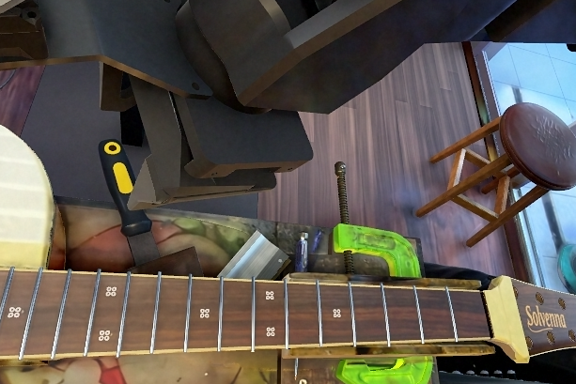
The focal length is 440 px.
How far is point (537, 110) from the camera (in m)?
1.41
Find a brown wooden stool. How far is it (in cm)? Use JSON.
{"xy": [552, 159], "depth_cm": 131.5}
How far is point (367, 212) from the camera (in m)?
1.61
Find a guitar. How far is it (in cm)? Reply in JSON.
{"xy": [12, 233], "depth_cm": 30.0}
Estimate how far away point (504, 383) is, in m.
0.68
